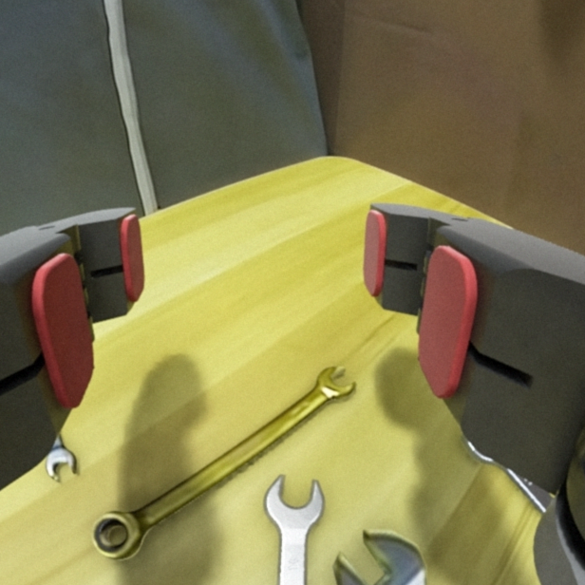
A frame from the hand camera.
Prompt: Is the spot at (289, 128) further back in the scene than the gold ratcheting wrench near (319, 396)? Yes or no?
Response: yes

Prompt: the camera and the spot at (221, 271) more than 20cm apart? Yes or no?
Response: yes

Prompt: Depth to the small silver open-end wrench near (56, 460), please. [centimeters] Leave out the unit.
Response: 14.6

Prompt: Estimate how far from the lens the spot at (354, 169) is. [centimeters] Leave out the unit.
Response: 49.1

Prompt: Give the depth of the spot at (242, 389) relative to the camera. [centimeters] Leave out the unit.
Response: 20.0

